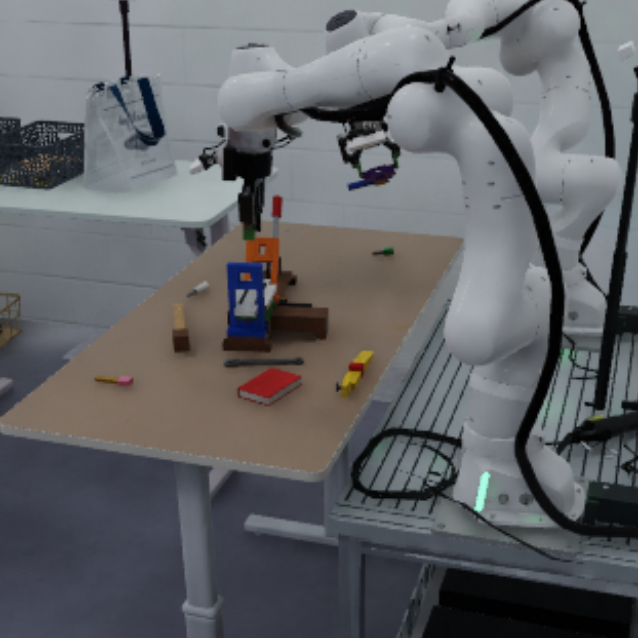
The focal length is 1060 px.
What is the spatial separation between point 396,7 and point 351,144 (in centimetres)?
153.7

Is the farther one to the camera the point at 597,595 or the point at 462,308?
the point at 597,595

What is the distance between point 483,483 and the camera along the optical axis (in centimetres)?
171.8

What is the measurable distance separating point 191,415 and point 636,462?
82.3cm

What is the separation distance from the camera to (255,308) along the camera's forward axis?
2.077m

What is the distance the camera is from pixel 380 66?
1660 mm

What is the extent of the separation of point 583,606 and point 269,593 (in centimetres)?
86.5

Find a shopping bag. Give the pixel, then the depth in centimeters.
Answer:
(117, 152), 305.8 centimeters

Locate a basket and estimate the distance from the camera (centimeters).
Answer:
[7, 148], 325.6 centimeters

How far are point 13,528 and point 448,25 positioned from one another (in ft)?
6.281

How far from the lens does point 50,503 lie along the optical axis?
3.248m

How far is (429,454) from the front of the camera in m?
1.978

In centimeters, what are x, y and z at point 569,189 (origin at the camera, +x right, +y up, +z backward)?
(54.6, 27.8, -235.1)

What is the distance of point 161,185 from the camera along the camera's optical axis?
3182 mm

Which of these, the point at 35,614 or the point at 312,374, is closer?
the point at 312,374

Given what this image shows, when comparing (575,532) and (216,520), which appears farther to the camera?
(216,520)

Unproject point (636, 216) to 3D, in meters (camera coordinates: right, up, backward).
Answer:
(1.075, 0.341, -3.630)

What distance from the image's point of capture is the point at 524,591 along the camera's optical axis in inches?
95.75

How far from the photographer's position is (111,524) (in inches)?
123.50
